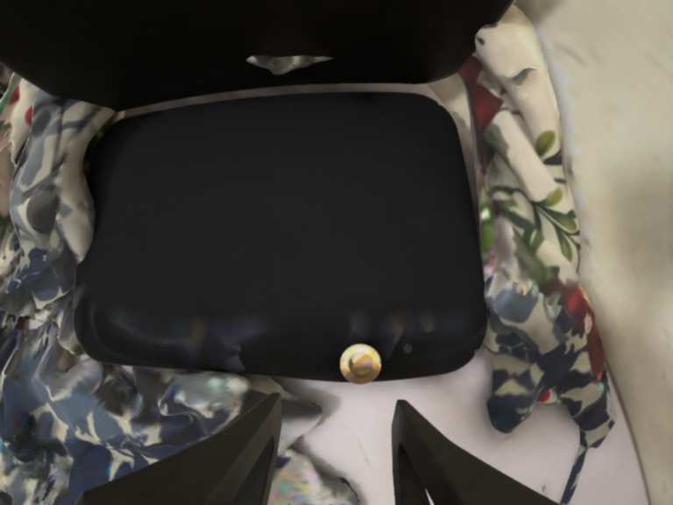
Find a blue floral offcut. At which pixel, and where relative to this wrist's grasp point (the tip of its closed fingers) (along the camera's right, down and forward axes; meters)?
(526, 334), offset (0.096, -0.012, 0.045)

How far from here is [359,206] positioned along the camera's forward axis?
0.17m

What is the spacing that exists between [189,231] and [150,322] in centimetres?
5.2

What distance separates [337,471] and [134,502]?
140mm

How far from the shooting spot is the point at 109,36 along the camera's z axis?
0.329ft

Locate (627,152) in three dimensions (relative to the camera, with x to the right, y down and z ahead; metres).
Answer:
(0.119, -0.041, 0.098)

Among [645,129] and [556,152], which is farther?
[556,152]

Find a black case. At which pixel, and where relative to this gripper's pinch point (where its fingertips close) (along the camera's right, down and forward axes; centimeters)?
(189, 200), offset (-7.9, -8.1, 6.2)

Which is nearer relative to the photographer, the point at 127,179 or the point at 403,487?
the point at 403,487

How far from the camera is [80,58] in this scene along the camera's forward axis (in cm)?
10.7

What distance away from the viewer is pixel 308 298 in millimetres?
157

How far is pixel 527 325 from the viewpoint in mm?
147

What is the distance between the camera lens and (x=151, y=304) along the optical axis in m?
0.15

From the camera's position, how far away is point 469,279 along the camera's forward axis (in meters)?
0.16

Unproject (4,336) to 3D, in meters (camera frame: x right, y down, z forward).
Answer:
(-0.236, 0.060, 0.153)

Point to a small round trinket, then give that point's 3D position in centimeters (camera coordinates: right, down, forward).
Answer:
(354,368), at (0.8, 5.1, 14.2)

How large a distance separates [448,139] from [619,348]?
0.529ft

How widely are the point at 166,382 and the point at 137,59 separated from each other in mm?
156

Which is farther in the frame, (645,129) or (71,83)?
(71,83)

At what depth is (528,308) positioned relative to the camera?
14.2 cm
